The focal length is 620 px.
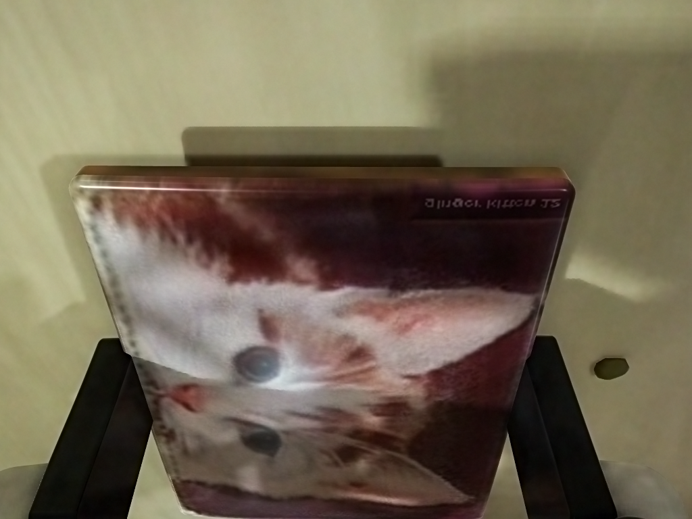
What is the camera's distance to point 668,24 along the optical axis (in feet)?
0.34

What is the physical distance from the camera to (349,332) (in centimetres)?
10.8

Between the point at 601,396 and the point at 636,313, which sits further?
the point at 601,396

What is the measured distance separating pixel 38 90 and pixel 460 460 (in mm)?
111

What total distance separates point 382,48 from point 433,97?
13 millimetres

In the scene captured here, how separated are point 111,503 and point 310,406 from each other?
0.128 ft

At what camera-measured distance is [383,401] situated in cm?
12.1

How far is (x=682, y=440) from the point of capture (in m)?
0.18

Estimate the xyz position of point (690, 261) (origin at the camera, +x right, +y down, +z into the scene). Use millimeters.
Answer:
(76, 1, 136)

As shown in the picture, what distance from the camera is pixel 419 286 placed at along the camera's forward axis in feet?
0.33

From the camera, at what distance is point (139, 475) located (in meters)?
0.19

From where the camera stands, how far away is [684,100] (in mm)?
112

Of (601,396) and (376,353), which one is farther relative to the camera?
(601,396)

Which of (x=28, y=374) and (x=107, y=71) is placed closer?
(x=107, y=71)

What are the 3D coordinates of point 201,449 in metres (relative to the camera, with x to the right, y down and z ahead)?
(-0.031, 0.041, 0.133)

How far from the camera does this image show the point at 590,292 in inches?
5.58

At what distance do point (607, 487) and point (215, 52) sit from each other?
0.09 meters
